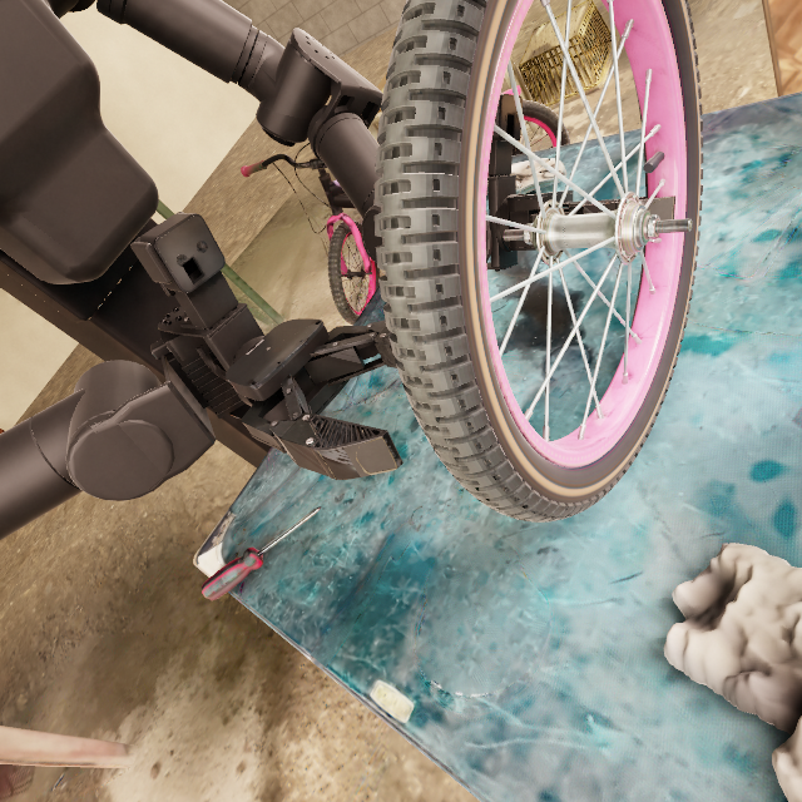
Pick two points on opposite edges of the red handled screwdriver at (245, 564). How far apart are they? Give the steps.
Real size ≈ 17.1 cm
Opposite edges: (204, 595), (320, 508)
Size in the image = √((320 − 204)² + (595 − 508)²) = 145 px
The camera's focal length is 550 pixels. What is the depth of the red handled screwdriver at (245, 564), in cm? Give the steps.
Distance = focal length × real size ÷ size in the image = 550 × 17.1 ÷ 145 = 64.9 cm
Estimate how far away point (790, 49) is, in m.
1.050
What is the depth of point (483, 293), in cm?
26.1
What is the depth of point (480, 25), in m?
0.221
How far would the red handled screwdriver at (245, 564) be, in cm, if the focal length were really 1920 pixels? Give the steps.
Distance = focal length × real size ÷ size in the image = 1920 × 17.1 ÷ 145 = 226.4 cm
